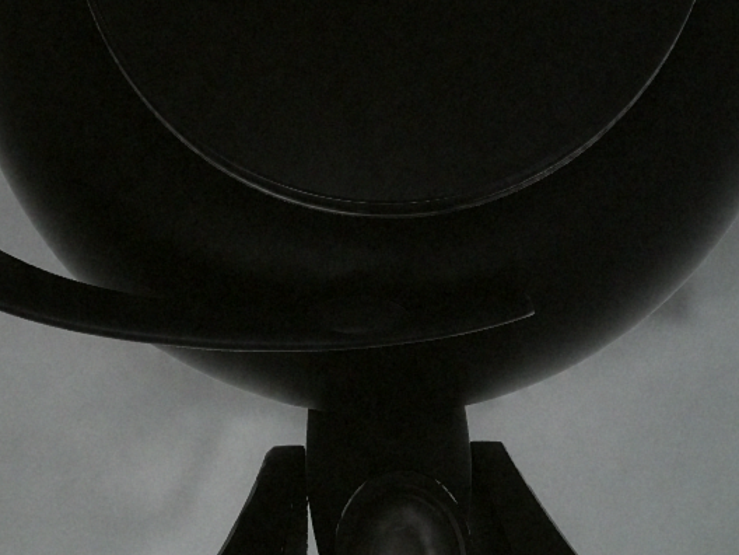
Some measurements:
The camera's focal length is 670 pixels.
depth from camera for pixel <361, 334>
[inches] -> about 2.9 in
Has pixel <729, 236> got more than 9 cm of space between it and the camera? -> yes
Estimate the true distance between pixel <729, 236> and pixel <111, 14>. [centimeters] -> about 14.9 cm
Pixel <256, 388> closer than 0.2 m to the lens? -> yes
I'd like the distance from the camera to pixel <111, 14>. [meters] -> about 0.073 m
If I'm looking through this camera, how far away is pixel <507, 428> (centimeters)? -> about 16.7 cm
